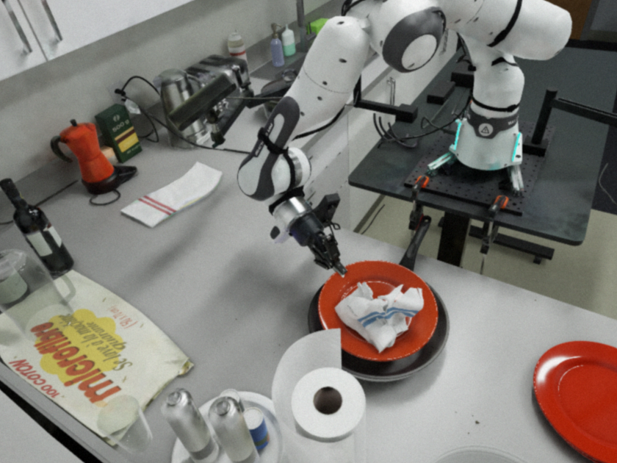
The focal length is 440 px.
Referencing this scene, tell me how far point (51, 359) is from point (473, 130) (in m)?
1.160

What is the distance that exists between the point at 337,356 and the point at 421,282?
333mm

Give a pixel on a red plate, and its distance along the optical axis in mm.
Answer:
(604, 399), 847 mm

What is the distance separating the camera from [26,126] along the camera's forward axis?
1.414 metres

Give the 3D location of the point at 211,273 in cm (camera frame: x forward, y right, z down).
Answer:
(120.3, -26.6, 11.4)

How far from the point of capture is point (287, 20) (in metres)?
2.396

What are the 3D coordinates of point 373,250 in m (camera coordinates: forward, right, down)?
(1.218, 0.181, 0.053)

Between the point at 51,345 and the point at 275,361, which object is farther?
the point at 51,345

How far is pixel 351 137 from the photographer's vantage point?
2.093m

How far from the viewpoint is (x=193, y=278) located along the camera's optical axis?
1.194m

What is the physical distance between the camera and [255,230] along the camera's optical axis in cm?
132.1

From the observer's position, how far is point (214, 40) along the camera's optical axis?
1.990 meters

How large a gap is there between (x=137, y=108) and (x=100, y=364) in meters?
1.000

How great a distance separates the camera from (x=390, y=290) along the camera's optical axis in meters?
1.005

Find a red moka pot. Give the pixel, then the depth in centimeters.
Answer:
(80, 140), 139.8 centimeters

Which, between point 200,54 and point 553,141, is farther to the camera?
point 200,54

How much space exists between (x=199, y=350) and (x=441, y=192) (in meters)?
0.721

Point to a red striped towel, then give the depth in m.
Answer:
(202, 187), 1.493 m

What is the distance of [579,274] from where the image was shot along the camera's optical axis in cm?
227.1

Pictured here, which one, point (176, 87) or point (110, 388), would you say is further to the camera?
point (176, 87)
